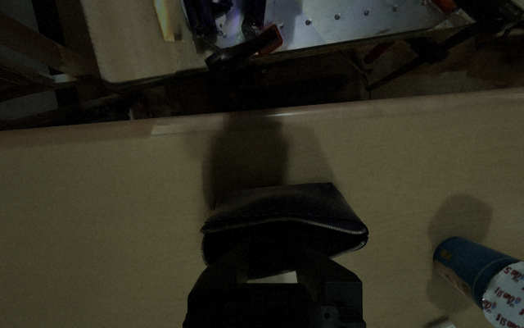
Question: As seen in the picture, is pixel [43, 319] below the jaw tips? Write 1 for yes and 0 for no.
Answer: 1

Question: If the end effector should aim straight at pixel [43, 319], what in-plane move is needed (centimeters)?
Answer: left 36.3 and down 17.9

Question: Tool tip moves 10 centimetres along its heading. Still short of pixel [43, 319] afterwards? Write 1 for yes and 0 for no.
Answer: 1

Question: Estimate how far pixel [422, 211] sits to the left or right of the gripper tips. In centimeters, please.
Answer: right 24.6

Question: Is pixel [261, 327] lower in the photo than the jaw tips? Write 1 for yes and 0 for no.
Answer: 1

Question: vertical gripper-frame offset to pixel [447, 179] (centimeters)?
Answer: up 4.8

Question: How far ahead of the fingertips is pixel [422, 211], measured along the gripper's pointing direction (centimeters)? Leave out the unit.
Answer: 12.9

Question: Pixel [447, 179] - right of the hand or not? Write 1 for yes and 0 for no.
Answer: 1

